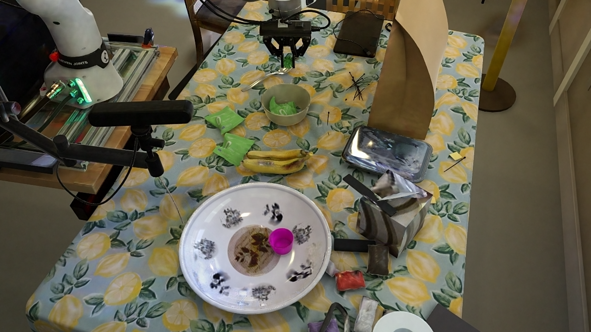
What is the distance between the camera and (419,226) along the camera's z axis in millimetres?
1093

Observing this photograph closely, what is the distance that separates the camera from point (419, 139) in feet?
4.342

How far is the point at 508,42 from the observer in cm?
233.6

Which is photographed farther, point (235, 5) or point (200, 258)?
point (235, 5)

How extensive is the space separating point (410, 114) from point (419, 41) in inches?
9.21

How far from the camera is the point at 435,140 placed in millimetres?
1320

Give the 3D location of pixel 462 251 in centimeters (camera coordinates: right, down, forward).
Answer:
(39.0, 20.1, 108.0)

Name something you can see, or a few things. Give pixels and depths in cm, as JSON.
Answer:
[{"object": "white snack packet", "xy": [370, 312], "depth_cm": 95.5}, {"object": "striped package", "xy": [395, 237], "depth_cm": 102.2}, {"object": "flat black bar", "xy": [357, 184], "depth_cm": 104.9}, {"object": "large white floral bowl", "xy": [254, 275], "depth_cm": 103.5}, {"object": "yellow pole stand", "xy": [492, 89], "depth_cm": 256.6}]

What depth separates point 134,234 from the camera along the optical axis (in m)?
1.125

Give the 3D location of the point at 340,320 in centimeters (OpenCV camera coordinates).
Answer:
(9.4, 32.6, 97.5)

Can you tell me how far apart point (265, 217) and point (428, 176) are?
44.9 cm

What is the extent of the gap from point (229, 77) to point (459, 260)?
90.5 centimetres

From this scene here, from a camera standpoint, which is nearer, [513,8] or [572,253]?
[572,253]

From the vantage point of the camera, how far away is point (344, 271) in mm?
1051

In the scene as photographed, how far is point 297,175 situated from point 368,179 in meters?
0.190

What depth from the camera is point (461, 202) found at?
1174mm

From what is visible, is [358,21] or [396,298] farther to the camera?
[358,21]

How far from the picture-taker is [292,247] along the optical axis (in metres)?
1.065
